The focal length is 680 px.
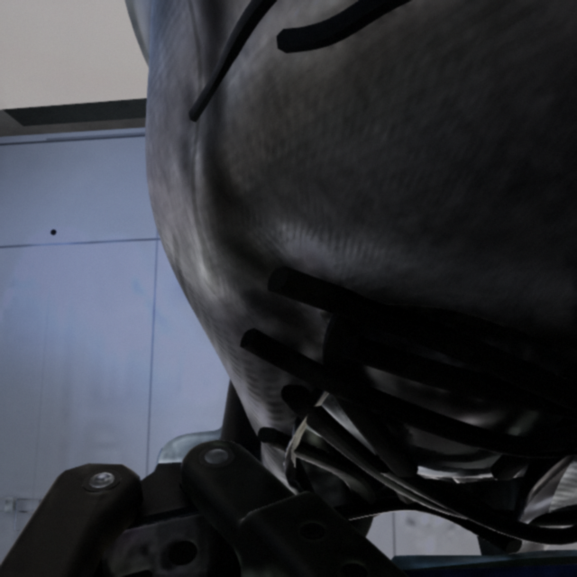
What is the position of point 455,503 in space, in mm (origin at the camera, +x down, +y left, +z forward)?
(35, -28, 112)

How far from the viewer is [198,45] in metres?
0.08

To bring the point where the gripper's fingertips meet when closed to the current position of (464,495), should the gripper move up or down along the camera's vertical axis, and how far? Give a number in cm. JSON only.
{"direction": "down", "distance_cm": 2.2}

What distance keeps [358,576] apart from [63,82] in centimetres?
43.8

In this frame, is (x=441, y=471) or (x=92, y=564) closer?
(x=92, y=564)

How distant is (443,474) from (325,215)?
0.241 feet

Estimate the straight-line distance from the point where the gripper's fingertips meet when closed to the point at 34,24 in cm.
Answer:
32.7

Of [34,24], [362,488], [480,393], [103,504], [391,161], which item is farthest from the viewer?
[34,24]

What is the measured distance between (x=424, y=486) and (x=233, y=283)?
1.94 inches

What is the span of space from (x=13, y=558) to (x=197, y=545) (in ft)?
0.10

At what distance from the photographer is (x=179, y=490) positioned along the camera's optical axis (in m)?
0.12

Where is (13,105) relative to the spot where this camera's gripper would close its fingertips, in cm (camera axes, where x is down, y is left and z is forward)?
(-15.5, 22.3, 31.7)

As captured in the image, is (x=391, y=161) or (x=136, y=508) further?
(x=136, y=508)

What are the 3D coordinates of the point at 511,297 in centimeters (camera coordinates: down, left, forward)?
(0.1, -2.3, 7.0)

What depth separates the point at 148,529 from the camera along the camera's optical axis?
0.11 metres

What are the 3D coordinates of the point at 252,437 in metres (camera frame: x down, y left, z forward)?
(0.027, 0.007, 0.125)

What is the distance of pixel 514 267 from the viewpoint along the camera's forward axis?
0.212 ft

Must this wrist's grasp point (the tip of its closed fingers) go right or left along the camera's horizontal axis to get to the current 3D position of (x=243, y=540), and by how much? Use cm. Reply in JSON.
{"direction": "left", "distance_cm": 3.3}

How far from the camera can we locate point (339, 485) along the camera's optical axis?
9.50 inches

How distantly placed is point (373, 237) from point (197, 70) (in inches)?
1.20

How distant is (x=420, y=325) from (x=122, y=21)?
1.174 ft

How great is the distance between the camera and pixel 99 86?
0.46 m

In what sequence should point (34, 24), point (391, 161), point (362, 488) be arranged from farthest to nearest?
point (34, 24), point (362, 488), point (391, 161)

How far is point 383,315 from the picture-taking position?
79 millimetres

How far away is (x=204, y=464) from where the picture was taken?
0.11 metres

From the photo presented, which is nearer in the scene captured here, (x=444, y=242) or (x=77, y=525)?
(x=444, y=242)

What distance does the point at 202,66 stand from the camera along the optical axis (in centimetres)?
7.8
